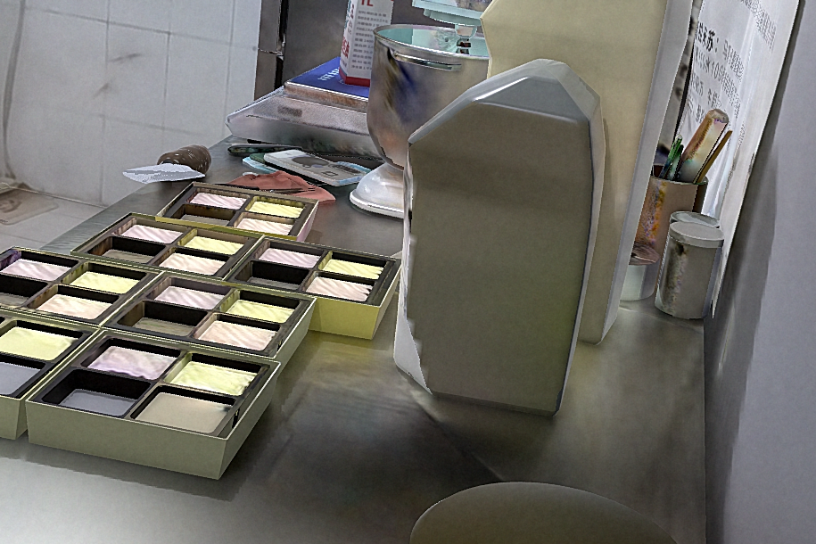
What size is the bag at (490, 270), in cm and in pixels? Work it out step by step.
True size ≈ 33.8 cm
Endpoints: (473, 403), (518, 66)
Size in pixels = √((518 − 473)² + (403 − 66)²) = 340 px
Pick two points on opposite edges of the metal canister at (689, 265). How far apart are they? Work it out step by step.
True size ≈ 12.7 cm
Endpoints: (680, 318), (698, 223)
Size in pixels = √((698 − 680)² + (318 − 223)²) = 97 px
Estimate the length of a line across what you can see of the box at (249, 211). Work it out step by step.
True size ≈ 18.6 cm
Endpoints: (171, 200), (313, 221)
Size in pixels = √((313 − 171)² + (221 − 200)²) = 144 px
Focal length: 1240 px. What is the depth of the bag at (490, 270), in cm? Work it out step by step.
Depth = focal length × true size ÷ size in pixels = 1240 × 33.8 ÷ 340 = 123.3 cm
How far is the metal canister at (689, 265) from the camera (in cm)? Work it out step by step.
Depth = focal length × true size ÷ size in pixels = 1240 × 12.7 ÷ 97 = 162.4 cm
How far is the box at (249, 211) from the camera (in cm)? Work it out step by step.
Depth = focal length × true size ÷ size in pixels = 1240 × 18.6 ÷ 144 = 160.2 cm
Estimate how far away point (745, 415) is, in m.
1.201
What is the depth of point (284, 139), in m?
2.072
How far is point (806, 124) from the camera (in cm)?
116.8
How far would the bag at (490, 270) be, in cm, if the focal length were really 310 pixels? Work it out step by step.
Depth = focal length × true size ÷ size in pixels = 310 × 33.8 ÷ 340 = 30.8 cm
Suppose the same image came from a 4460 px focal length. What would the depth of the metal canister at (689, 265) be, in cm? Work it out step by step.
Depth = focal length × true size ÷ size in pixels = 4460 × 12.7 ÷ 97 = 583.9 cm
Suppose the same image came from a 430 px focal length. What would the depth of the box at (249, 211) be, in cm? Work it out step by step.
Depth = focal length × true size ÷ size in pixels = 430 × 18.6 ÷ 144 = 55.5 cm
